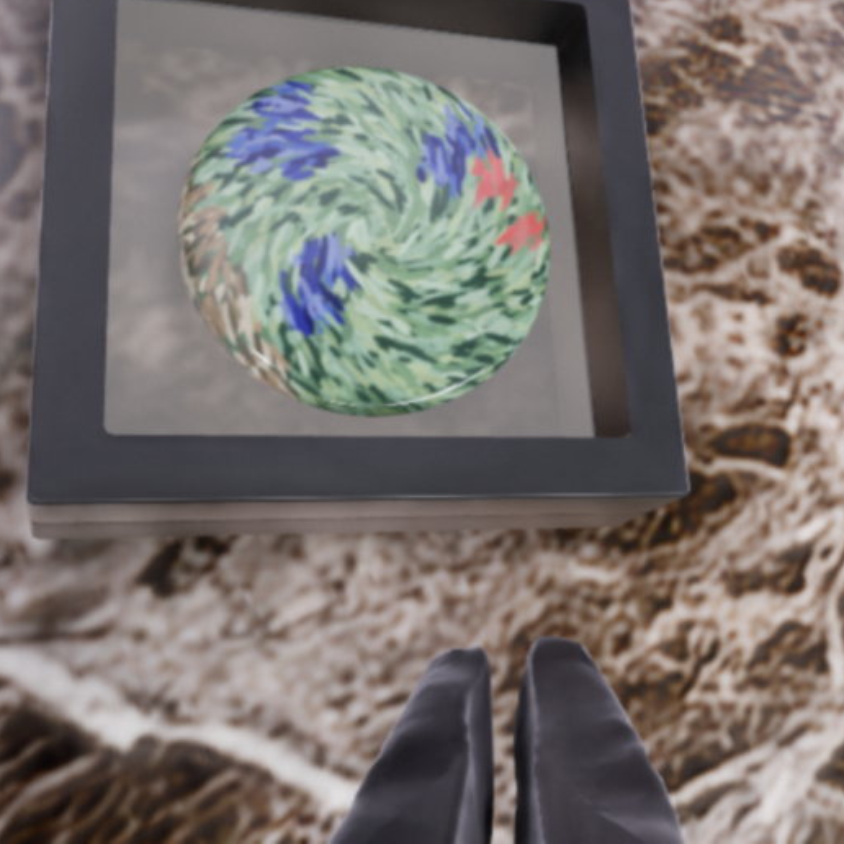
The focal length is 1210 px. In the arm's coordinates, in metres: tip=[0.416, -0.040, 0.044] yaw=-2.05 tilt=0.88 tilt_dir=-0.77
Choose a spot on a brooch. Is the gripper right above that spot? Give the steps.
Brooch: pixel (349, 211)
Going straight down, the gripper lands at: (357, 729)
Offset right in the image ≈ -0.008 m
Offset up in the image ≈ 0.056 m
Image right, in the arm's axes = (cos(yaw), sin(yaw)) = (cos(-2.05), sin(-2.05)) = (-0.461, -0.887)
Image up, in the arm's axes = (-sin(yaw), cos(yaw)) = (0.887, -0.461)
Move = offset right · image right + offset up · image up = -0.008 · (-0.461, -0.887) + 0.056 · (0.887, -0.461) = (0.053, -0.019) m
New position = tip + move = (0.416, -0.040) + (0.053, -0.019) = (0.469, -0.059) m
Length of the move = √(0.053² + (-0.019)²) = 0.056 m
Lined up (within 0.02 m)? 0.056 ≥ 0.02, so no
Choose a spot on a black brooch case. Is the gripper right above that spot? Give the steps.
Black brooch case: pixel (548, 66)
Going straight down, the gripper lands at: (357, 729)
Offset right in the image ≈ 0.019 m
Offset up in the image ≈ 0.083 m
Image right, in the arm's axes = (cos(yaw), sin(yaw)) = (cos(-2.05), sin(-2.05)) = (-0.461, -0.887)
Image up, in the arm's axes = (-sin(yaw), cos(yaw)) = (0.887, -0.461)
Move = offset right · image right + offset up · image up = 0.019 · (-0.461, -0.887) + 0.083 · (0.887, -0.461) = (0.065, -0.055) m
New position = tip + move = (0.416, -0.040) + (0.065, -0.055) = (0.481, -0.095) m
Length of the move = √(0.065² + (-0.055)²) = 0.085 m
Lined up (within 0.02 m)? 0.085 ≥ 0.02, so no
